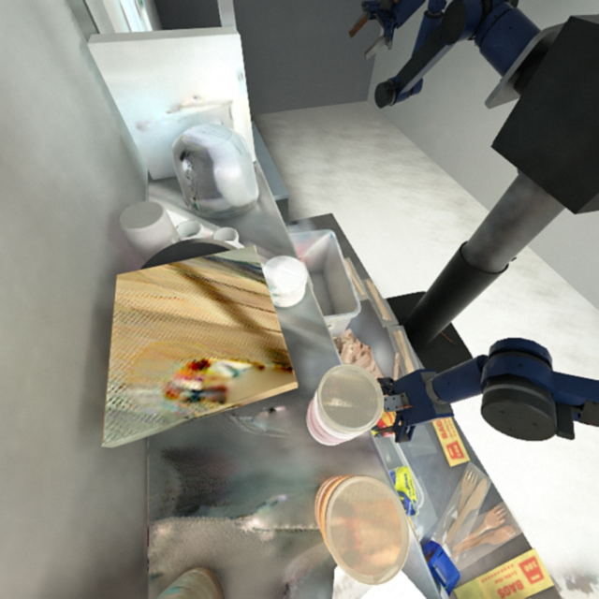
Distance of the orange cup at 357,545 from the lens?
0.179 metres.
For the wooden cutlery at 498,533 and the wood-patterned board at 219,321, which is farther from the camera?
The wooden cutlery.
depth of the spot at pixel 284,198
1.683 metres.
